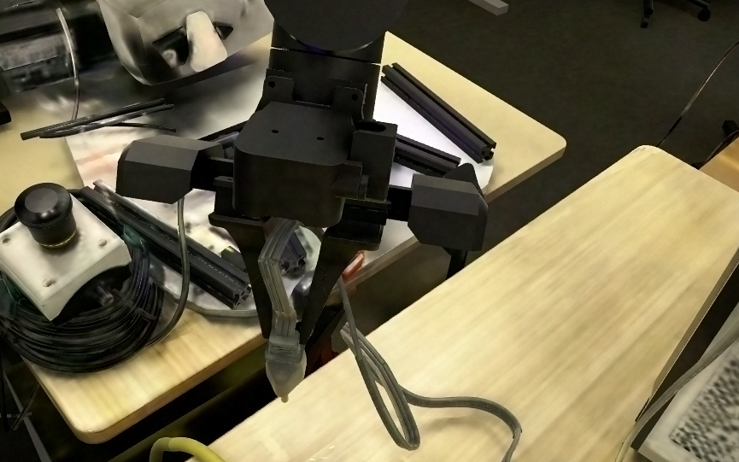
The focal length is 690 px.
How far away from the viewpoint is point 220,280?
619 mm

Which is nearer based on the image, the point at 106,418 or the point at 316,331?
the point at 106,418

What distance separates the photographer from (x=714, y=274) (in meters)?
0.722

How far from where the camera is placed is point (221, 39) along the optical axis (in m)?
0.851

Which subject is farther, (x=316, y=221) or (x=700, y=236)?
(x=700, y=236)

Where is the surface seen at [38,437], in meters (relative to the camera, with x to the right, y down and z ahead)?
(-0.374, 0.234, 0.791)

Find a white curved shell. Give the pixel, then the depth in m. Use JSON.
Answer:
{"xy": [205, 18], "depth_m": 0.804}

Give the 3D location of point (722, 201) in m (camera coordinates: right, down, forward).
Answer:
(0.424, -0.036, 0.819)

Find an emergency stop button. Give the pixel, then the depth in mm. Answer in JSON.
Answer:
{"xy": [75, 256], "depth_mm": 552}

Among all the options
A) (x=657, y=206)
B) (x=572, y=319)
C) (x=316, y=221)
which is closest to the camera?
(x=316, y=221)

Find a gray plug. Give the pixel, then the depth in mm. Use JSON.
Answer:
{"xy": [290, 356], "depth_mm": 385}

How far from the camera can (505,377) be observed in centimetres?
59.9

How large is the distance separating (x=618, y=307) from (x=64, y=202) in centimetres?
50.9

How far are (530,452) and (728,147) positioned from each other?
74.3 cm

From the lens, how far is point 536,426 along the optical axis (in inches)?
22.31

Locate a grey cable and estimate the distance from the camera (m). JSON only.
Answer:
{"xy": [395, 394], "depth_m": 0.478}

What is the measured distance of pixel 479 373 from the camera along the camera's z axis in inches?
23.63

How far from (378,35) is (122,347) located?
0.441m

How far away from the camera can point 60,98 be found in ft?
2.810

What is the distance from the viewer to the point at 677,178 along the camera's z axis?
84.6cm

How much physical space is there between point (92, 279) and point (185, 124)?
305 mm
